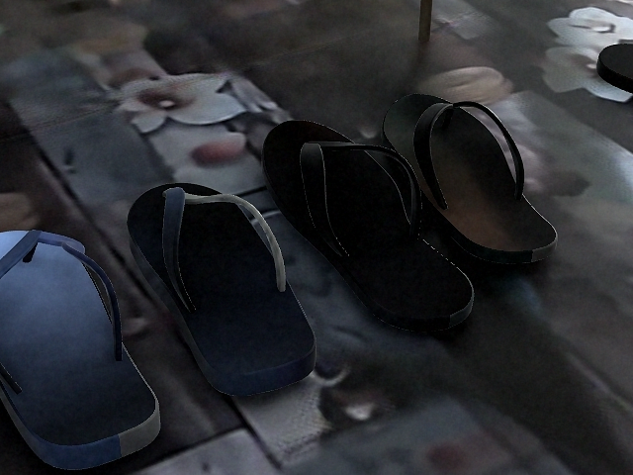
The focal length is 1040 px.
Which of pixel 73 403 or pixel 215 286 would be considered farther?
pixel 215 286

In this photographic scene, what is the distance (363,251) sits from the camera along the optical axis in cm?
75.6

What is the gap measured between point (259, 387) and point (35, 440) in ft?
0.441

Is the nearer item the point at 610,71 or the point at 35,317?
the point at 35,317

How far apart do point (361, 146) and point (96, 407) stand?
296 mm

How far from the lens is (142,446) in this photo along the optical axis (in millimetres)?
601

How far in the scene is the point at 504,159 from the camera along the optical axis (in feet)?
2.824

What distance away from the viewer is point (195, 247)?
741mm

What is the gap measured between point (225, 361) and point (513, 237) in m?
0.247

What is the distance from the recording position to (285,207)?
800 millimetres

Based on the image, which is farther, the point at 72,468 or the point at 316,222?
the point at 316,222

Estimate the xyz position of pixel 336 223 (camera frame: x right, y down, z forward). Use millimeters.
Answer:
(15, -11, 784)

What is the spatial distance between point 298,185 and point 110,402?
270 millimetres

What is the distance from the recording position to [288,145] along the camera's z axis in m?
0.856

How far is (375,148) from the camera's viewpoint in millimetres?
785

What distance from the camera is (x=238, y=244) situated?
74.6 centimetres

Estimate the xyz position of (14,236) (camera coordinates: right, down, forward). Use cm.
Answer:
(-21.5, -0.1, 74.6)
